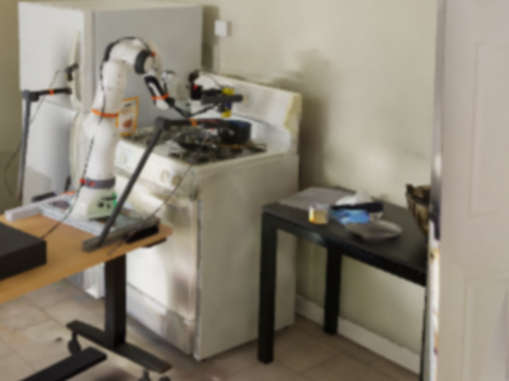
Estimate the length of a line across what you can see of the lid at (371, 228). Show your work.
Real size ≈ 21.5 cm
Edges: (346, 228), (400, 228)
Apparent size = 400 − 346 = 54 px
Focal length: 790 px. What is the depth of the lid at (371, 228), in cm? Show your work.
Distance from the camera = focal length × real size ÷ apparent size = 790 × 21.5 ÷ 54 = 314.5 cm
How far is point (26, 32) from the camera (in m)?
4.365
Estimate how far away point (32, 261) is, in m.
2.801
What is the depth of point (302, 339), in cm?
382.9
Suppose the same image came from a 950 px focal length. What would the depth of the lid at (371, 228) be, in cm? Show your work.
Distance from the camera = focal length × real size ÷ apparent size = 950 × 21.5 ÷ 54 = 378.2 cm
